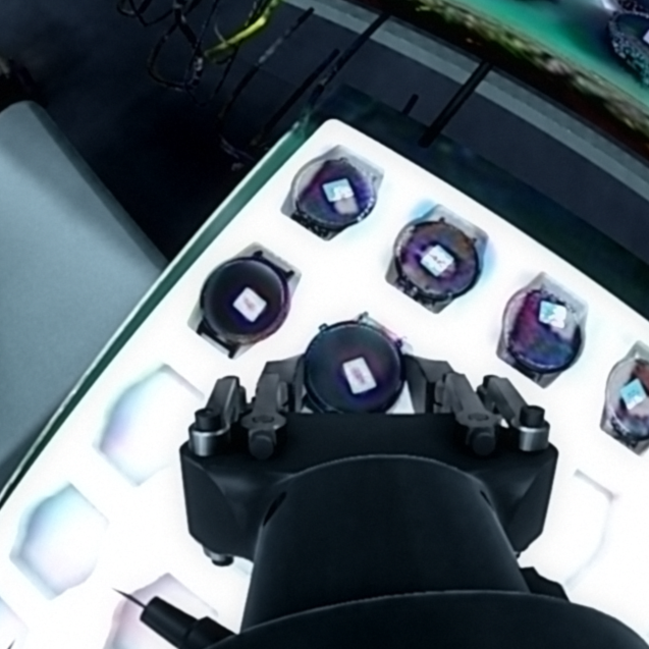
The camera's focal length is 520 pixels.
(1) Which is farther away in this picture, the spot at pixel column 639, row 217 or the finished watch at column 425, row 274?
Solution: The spot at pixel column 639, row 217.
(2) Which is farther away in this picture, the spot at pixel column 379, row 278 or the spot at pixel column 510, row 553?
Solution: The spot at pixel column 379, row 278.
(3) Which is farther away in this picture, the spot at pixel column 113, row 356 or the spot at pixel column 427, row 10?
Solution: The spot at pixel column 113, row 356.
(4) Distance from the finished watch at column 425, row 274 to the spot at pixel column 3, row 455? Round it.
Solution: About 26 in.
